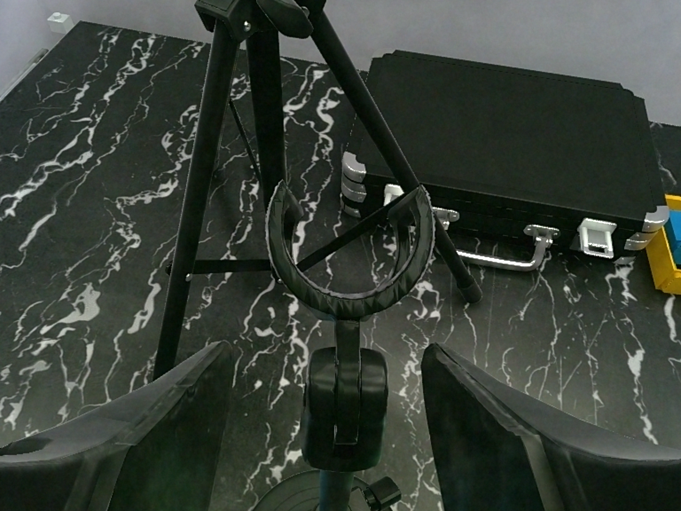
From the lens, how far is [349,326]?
126 millimetres

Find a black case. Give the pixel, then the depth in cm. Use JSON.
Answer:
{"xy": [497, 155], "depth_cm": 51.5}

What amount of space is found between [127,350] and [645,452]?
0.444 meters

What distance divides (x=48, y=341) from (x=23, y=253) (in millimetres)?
106

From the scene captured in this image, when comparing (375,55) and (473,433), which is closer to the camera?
(473,433)

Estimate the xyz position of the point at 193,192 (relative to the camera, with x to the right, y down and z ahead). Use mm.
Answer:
(-82, -35, 297)

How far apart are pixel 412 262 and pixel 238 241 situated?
0.411 m

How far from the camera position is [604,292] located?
0.503m

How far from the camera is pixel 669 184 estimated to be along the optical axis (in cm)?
59.2

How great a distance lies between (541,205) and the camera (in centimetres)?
48.1

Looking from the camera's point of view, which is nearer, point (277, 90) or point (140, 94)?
point (277, 90)

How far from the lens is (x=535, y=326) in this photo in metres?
0.478

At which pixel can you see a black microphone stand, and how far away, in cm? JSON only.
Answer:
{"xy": [347, 441], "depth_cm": 12.0}

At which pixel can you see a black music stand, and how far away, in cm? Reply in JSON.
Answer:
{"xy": [265, 81], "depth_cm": 30.3}

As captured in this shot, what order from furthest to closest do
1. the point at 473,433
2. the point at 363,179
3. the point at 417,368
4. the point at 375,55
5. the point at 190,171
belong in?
the point at 375,55 → the point at 363,179 → the point at 417,368 → the point at 190,171 → the point at 473,433

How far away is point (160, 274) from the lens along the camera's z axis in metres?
0.496

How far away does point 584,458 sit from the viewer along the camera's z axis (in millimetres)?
66

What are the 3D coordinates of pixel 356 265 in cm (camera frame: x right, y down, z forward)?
(1.5, 1.0, 51.0)

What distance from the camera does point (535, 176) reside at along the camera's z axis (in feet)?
1.639

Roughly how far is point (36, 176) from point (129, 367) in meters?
0.261
